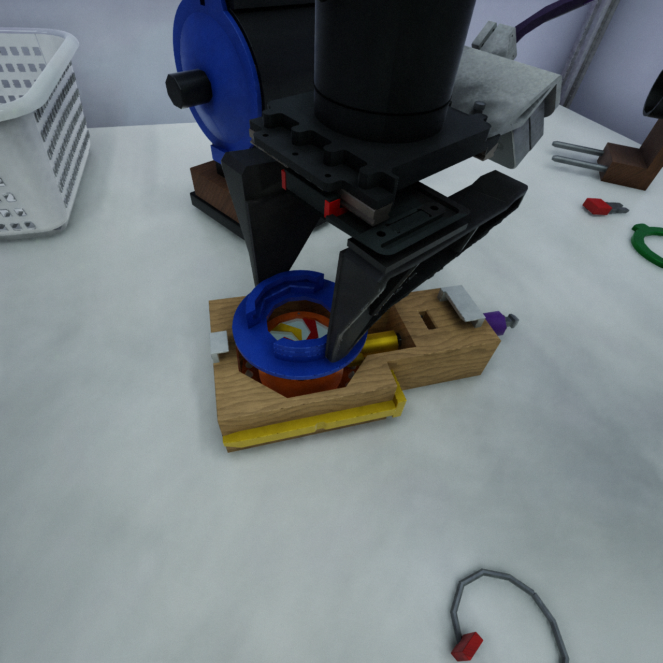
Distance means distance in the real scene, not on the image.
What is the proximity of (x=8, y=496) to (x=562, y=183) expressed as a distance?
62.6 centimetres

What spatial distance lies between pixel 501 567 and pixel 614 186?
52.4cm

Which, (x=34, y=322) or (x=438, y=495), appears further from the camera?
(x=34, y=322)

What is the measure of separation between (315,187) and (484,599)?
0.204 meters

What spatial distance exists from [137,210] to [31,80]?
0.214m

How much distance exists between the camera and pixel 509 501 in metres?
0.214

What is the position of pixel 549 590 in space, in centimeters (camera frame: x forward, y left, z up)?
(18.6, -10.8, -12.8)

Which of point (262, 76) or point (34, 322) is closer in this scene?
point (262, 76)

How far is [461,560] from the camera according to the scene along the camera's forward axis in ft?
0.632

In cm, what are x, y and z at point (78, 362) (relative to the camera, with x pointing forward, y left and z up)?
(25.9, 17.3, -2.1)

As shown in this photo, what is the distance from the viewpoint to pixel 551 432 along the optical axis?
24.5 centimetres

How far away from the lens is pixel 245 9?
24.9cm

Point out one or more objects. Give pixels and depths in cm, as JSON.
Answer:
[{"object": "white plastic basket", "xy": [22, 178], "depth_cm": 29.9}, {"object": "ring", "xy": [300, 365], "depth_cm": 20.2}]

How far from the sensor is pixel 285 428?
0.210 m

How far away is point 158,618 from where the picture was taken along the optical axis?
6.67 inches

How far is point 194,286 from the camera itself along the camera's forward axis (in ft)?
1.040

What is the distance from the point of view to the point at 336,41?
129 mm

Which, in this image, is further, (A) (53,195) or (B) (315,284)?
(A) (53,195)
